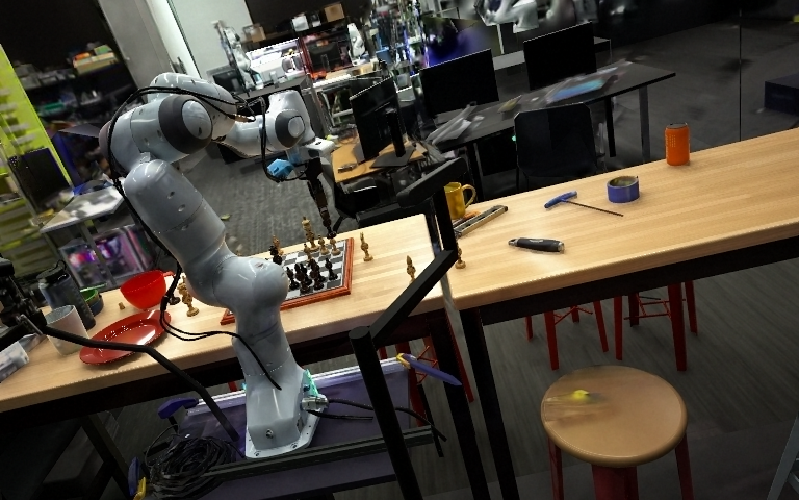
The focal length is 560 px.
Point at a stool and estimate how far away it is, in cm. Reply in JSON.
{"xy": [624, 435], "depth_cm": 127.0}
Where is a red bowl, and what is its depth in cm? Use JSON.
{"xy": [149, 289], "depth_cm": 176.2}
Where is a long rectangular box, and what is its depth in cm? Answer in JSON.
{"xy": [490, 213], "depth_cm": 176.5}
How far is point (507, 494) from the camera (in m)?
1.691
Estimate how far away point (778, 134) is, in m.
1.806
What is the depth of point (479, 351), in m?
1.473
